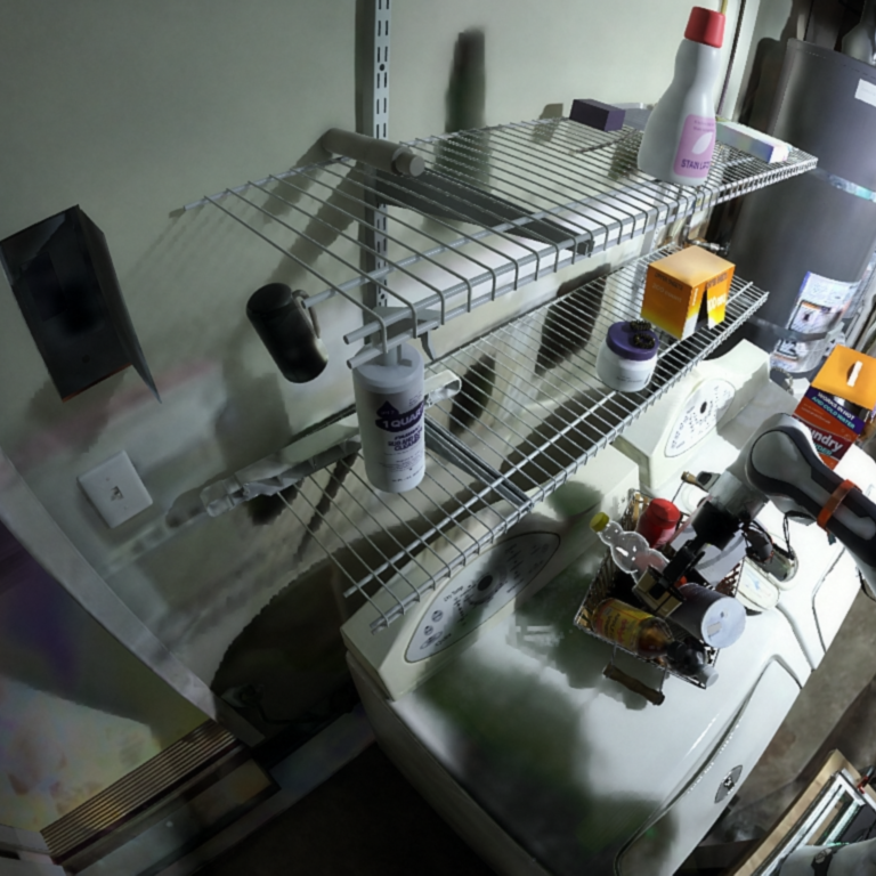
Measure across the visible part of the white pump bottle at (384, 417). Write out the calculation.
Real span ≈ 7.9 cm
Edge pixels: (357, 417), (424, 417)
Span in pixels = 424 − 357 = 67 px
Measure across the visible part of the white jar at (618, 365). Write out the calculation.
Real span ≈ 9.7 cm
Edge pixels: (596, 359), (651, 376)
Span in pixels = √((651 − 596)² + (376 − 359)²) = 58 px
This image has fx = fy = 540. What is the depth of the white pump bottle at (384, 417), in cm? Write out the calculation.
Distance = focal length × real span ÷ span in pixels = 540 × 7.9 ÷ 67 = 63.7 cm
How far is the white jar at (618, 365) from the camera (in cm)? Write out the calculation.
Distance = focal length × real span ÷ span in pixels = 540 × 9.7 ÷ 58 = 90.3 cm
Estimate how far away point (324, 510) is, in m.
0.964
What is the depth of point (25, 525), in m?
0.490
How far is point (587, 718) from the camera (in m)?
0.802
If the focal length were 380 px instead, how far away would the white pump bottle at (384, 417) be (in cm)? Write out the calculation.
Distance = focal length × real span ÷ span in pixels = 380 × 7.9 ÷ 67 = 44.8 cm
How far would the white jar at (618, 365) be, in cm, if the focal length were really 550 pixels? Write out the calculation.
Distance = focal length × real span ÷ span in pixels = 550 × 9.7 ÷ 58 = 92.0 cm
